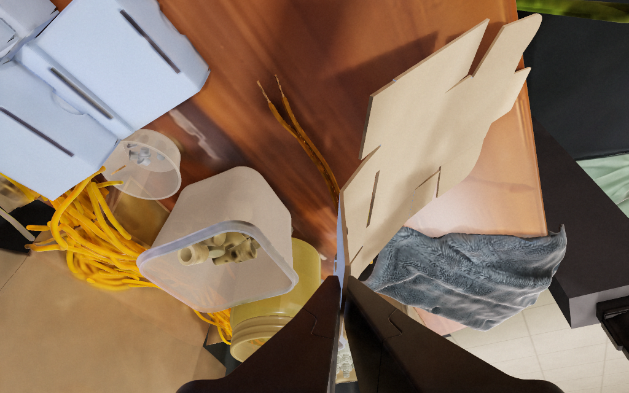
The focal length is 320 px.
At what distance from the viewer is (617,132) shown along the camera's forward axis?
89.0 cm

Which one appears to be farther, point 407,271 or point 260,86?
point 407,271

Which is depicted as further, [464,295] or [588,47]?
[588,47]

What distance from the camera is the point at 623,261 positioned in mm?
502

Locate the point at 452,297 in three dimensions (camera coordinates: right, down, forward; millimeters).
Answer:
(195, 143, 453)

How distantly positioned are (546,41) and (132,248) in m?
0.892

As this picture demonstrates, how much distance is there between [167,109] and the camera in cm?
22.2

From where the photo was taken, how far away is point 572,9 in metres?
0.512

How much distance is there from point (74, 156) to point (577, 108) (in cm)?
106.1

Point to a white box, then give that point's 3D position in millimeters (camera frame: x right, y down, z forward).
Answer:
[110, 42], at (-121, -92, 191)

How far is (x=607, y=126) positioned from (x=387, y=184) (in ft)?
3.447

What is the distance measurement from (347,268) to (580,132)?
3.573 feet

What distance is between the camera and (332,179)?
0.902 ft

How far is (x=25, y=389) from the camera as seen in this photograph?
272 mm

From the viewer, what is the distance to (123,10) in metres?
0.178

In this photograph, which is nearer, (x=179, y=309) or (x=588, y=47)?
(x=179, y=309)

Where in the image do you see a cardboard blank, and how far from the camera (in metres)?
(405, 110), 0.140 metres

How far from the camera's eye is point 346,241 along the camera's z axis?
0.106m

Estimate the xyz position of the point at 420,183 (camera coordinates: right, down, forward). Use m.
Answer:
(0.075, -0.009, 0.227)

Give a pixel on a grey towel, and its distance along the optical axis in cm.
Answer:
(446, 265), 38.3 cm
